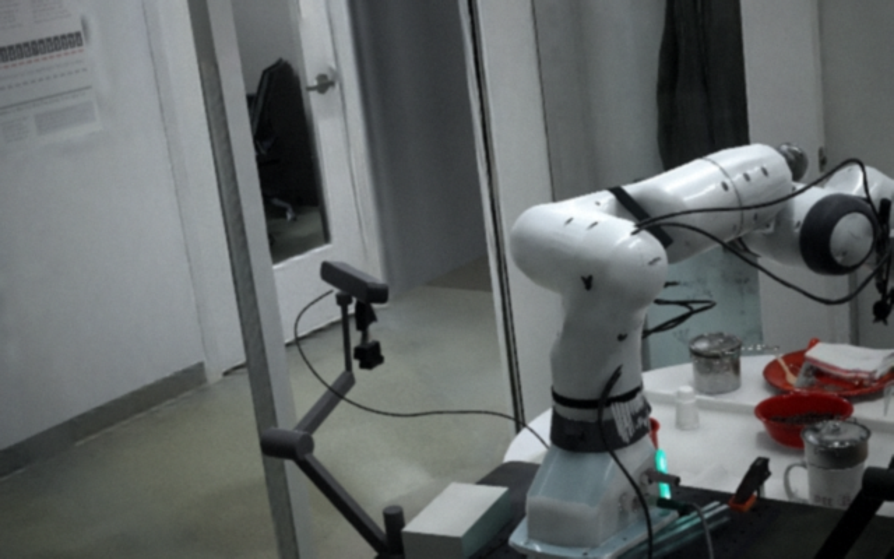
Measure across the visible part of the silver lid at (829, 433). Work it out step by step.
True size ≈ 9.2 cm
Opposite edges: (803, 433), (868, 433)
Apparent size = 868 - 803 = 65 px
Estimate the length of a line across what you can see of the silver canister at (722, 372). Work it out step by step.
True size ≈ 8.7 cm
Opposite edges: (693, 374), (740, 372)
Apparent size = √((740 - 693)² + (374 - 372)²) = 47 px
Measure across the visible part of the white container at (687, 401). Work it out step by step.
True size ≈ 7.9 cm
Opposite edges: (687, 385), (687, 430)
Apparent size = 430 - 385 = 45 px
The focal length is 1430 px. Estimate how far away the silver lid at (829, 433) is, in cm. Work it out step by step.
Depth = focal length × true size / apparent size = 1430 × 9.2 / 65 = 202.4 cm
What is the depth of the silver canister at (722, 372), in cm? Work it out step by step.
Depth = focal length × true size / apparent size = 1430 × 8.7 / 47 = 264.7 cm
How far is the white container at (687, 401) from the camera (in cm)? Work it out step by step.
Depth = focal length × true size / apparent size = 1430 × 7.9 / 45 = 251.0 cm
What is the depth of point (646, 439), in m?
1.765
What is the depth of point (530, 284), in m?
3.902
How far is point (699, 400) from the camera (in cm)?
260.8
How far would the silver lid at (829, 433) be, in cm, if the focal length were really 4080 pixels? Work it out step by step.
Depth = focal length × true size / apparent size = 4080 × 9.2 / 65 = 577.5 cm
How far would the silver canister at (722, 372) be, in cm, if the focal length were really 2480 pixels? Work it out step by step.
Depth = focal length × true size / apparent size = 2480 × 8.7 / 47 = 459.1 cm
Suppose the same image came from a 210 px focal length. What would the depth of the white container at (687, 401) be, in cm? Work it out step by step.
Depth = focal length × true size / apparent size = 210 × 7.9 / 45 = 36.9 cm
